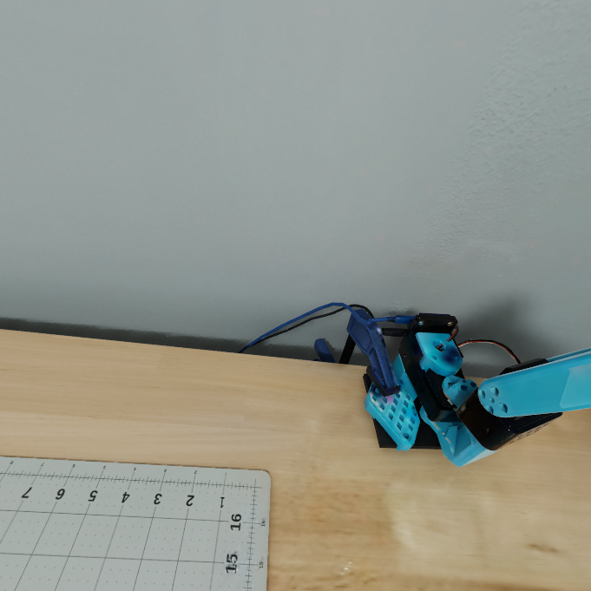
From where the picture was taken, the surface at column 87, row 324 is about 0.453 m away.
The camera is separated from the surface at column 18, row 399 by 0.265 m.
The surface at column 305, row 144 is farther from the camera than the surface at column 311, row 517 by 0.076 m.
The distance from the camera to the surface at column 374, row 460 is 0.266 m.
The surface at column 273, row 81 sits 0.269 m from the camera.
